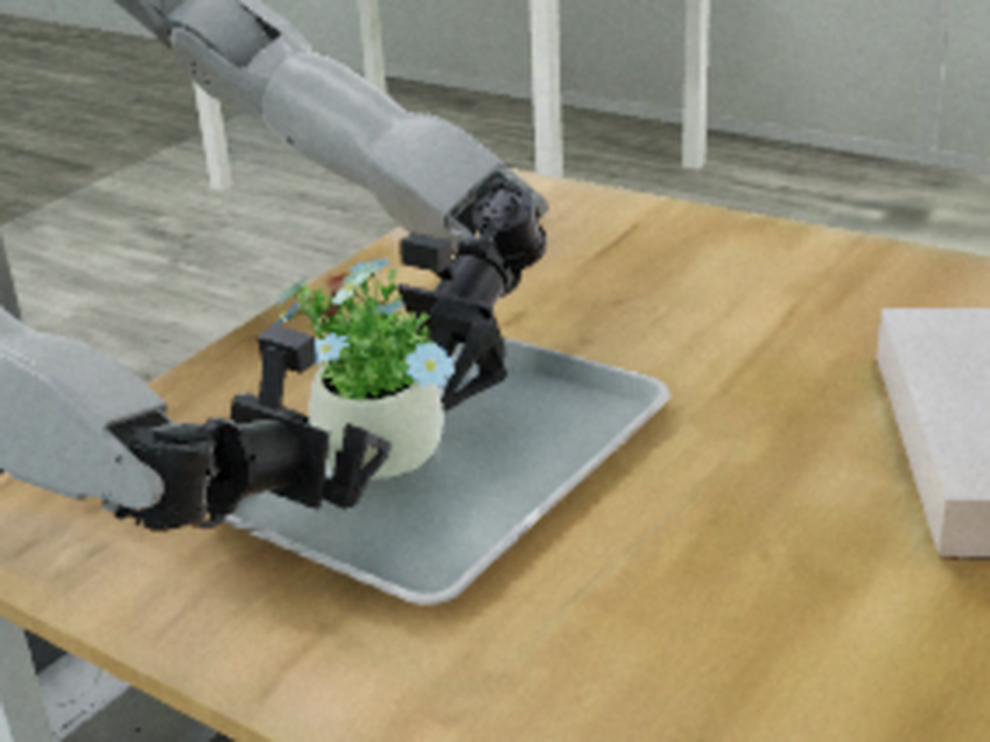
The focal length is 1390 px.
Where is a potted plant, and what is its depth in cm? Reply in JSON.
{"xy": [372, 355], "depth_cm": 119.8}
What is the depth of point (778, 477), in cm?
122.4
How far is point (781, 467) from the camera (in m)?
1.24
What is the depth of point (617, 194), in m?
1.80
